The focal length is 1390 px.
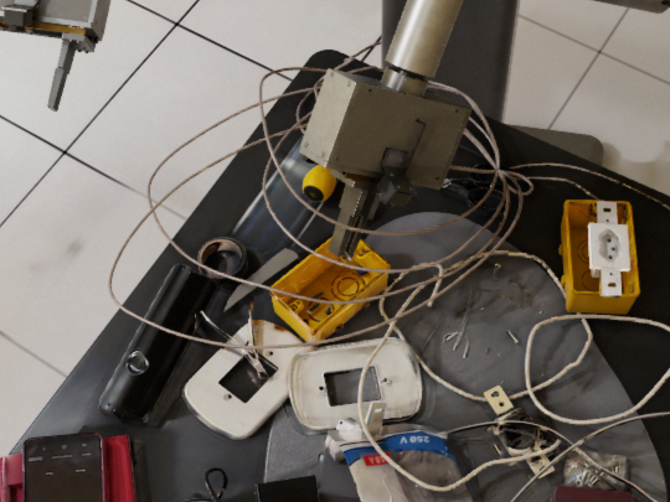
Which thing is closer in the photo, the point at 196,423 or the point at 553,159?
the point at 196,423

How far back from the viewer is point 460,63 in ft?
5.679

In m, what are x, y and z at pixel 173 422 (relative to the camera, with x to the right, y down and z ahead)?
(-0.154, 0.163, 1.319)

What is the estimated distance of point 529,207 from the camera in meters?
1.439

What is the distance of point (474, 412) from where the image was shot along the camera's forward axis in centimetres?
131.8

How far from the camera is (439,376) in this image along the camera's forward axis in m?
1.338

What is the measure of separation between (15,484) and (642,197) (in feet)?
2.252

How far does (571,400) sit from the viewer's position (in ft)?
4.340

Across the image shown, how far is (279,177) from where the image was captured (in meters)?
1.464

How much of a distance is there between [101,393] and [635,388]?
0.508 m

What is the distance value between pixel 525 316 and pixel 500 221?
11.3 cm

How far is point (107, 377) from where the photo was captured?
1344mm

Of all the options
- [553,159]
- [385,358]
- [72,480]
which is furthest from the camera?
[553,159]

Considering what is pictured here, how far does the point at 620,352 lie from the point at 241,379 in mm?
363

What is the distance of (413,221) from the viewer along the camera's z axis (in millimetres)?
1431

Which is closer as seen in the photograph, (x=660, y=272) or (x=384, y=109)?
(x=384, y=109)

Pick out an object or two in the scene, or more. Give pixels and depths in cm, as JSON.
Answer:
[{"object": "black case", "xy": [153, 365], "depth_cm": 132.6}, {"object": "white cover plate", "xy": [245, 419], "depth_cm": 131.3}, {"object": "phone", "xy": [76, 485], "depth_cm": 125.6}, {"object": "grey wire coil", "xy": [506, 189], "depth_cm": 141.9}]

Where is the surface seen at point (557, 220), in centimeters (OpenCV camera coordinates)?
(22.5, -3.2, 143.0)
